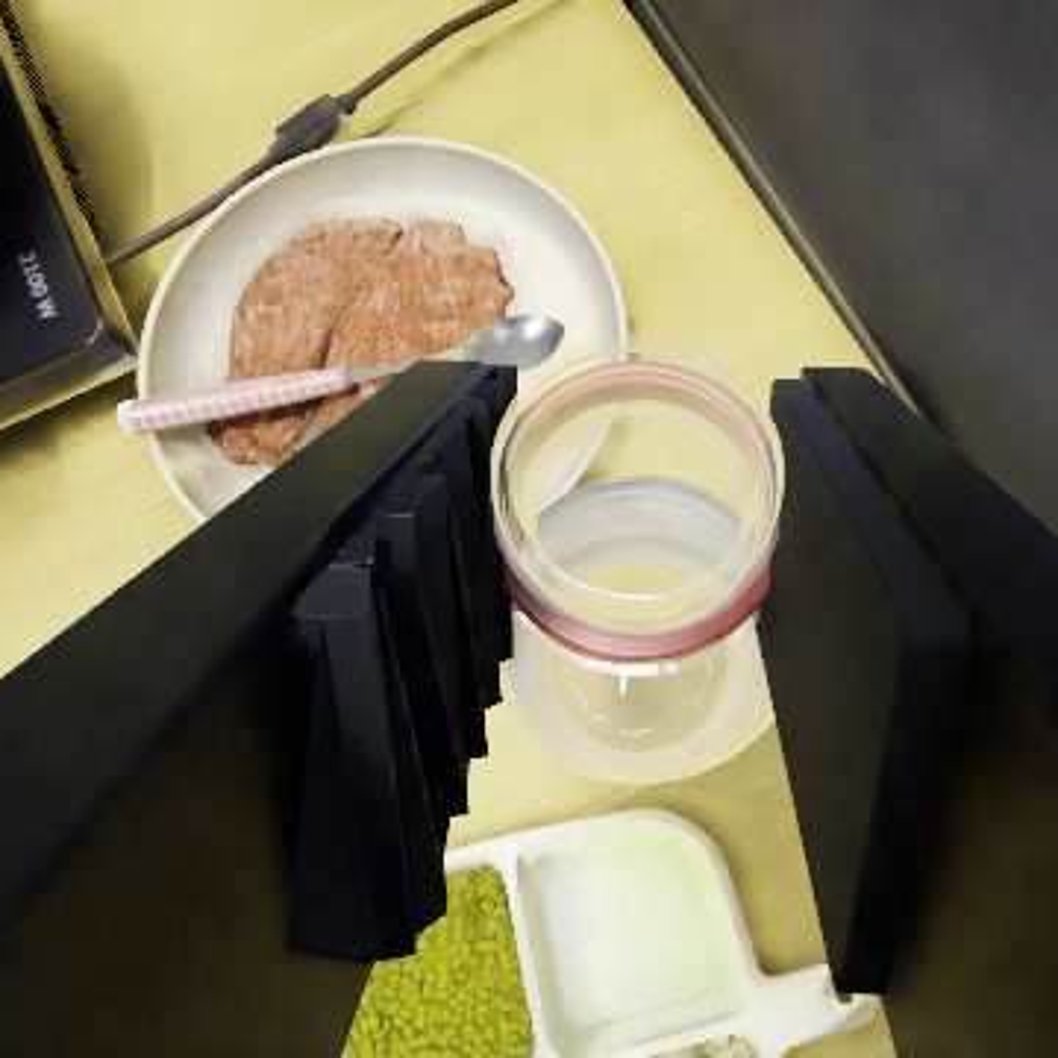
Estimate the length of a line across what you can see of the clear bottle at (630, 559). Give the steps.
Actual size ~ 2.4 cm
Edge pixels: (505, 559), (769, 559)
Apparent size = 769 - 505 = 264 px
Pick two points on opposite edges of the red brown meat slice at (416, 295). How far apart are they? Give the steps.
Actual size ~ 8.2 cm
Edge pixels: (335, 333), (497, 258)
Apparent size = sqrt((497 - 335)**2 + (333 - 258)**2) = 179 px
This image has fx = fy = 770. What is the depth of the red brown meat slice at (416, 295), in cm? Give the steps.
Distance from the camera = focal length * actual size / apparent size = 770 * 8.2 / 179 = 35.3 cm
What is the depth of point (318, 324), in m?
0.358
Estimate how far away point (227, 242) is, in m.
0.362
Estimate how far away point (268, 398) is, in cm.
32.6
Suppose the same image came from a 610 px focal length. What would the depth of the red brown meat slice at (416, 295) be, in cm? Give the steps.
Distance from the camera = focal length * actual size / apparent size = 610 * 8.2 / 179 = 27.9 cm
